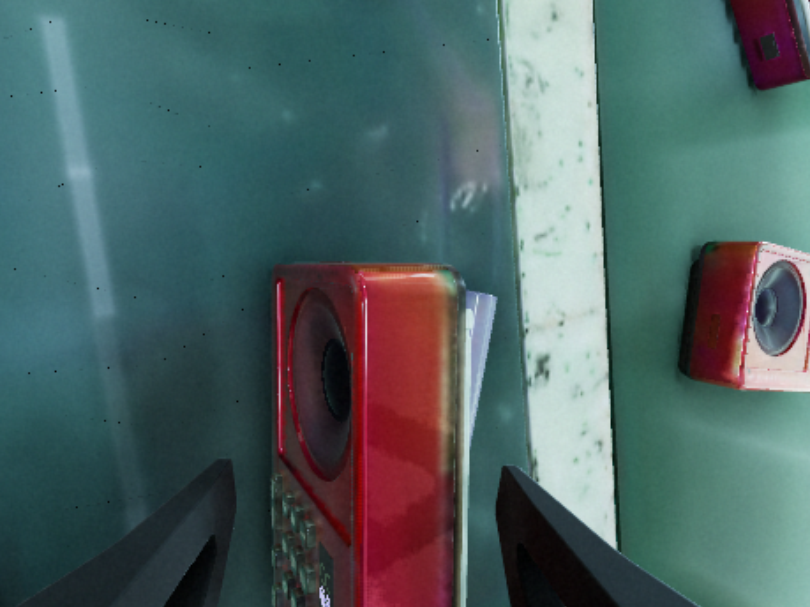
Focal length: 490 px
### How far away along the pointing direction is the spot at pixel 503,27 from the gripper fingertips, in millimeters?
Around 135mm

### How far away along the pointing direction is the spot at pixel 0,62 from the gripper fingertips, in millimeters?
Around 57mm

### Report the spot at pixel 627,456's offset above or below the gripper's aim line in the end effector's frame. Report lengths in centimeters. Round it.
9cm down

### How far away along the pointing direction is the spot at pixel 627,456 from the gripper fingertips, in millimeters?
Around 112mm

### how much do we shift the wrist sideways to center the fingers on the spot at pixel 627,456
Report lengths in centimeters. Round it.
13cm right

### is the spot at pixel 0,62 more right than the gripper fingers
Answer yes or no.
No

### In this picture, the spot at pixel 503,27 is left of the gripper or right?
Right

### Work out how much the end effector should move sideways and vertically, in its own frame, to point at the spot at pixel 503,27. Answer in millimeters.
52mm right and 97mm up

